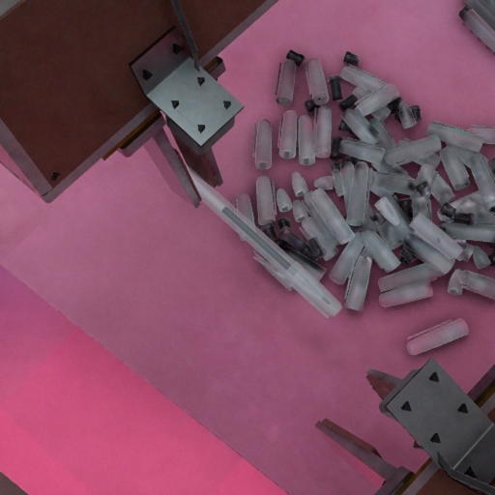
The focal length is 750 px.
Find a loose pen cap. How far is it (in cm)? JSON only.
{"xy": [360, 183], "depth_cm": 46.6}
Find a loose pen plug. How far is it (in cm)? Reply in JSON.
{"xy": [317, 251], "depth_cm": 46.4}
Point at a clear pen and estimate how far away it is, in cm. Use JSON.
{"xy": [237, 218], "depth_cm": 41.3}
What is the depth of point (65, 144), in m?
0.31
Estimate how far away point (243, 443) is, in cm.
43.9
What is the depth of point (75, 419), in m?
0.44
